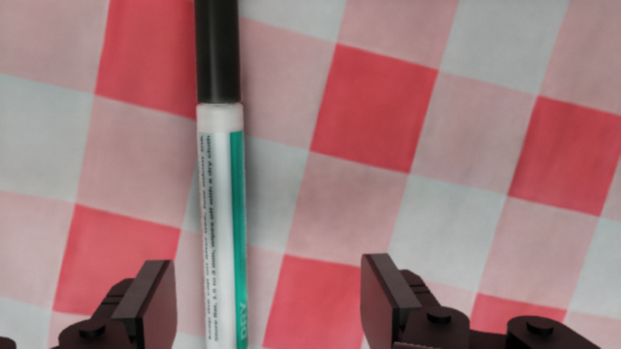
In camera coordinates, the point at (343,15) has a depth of 20.3 cm.
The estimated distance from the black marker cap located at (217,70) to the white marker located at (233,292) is 8.0 cm.
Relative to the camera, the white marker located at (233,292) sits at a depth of 20.6 cm.
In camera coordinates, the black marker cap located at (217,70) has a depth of 18.8 cm.
